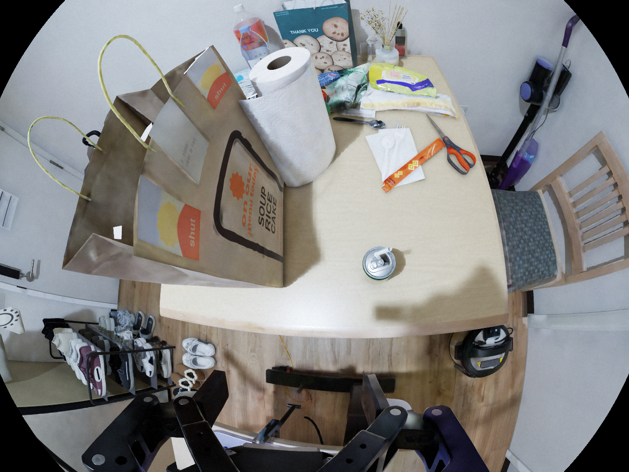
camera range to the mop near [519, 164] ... 35 inches
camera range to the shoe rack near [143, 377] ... 44 inches
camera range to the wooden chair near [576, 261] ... 21 inches
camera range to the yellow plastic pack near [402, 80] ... 22 inches
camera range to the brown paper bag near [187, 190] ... 9 inches
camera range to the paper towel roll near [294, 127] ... 15 inches
